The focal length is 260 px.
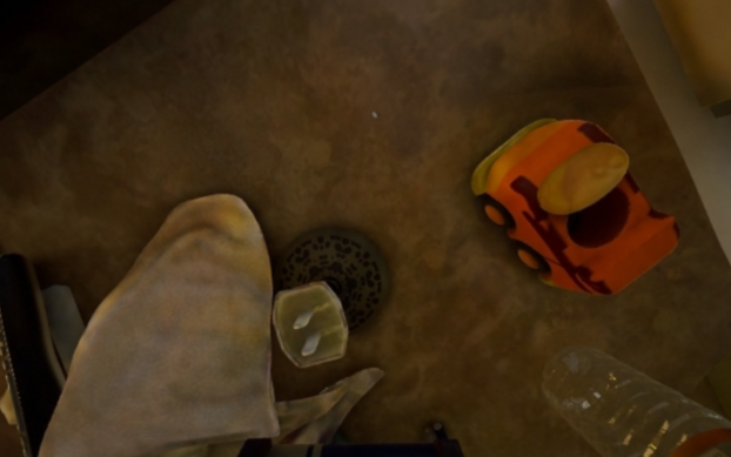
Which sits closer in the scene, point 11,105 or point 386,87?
point 386,87

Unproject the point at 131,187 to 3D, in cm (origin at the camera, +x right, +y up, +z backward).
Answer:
(-18.8, 3.1, -21.7)

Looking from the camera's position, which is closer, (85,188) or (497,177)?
(497,177)

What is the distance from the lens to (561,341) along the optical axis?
0.22 m

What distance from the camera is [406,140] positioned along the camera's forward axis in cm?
21.6

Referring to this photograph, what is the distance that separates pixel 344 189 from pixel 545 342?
218 millimetres

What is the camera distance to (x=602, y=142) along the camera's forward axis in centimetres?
16.1

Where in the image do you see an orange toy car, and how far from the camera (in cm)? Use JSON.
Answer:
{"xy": [549, 202], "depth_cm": 15.5}

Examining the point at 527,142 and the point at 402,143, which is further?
the point at 402,143

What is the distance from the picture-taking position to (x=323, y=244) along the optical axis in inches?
8.09

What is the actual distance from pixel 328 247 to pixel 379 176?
0.230 ft

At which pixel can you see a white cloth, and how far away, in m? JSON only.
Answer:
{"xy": [202, 377], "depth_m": 0.163}

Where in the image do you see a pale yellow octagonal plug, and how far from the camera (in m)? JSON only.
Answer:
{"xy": [315, 338], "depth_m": 0.122}

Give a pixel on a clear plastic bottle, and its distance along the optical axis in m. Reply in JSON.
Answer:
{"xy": [588, 383], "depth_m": 0.175}

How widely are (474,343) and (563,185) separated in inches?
5.62

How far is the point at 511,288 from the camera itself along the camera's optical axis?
0.22m

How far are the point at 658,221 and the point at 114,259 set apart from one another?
39.3cm

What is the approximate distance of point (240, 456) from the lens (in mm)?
65

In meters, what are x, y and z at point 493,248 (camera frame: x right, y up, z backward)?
(0.108, -0.019, -0.218)

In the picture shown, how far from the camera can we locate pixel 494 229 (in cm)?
21.7

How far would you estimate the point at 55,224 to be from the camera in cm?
21.7
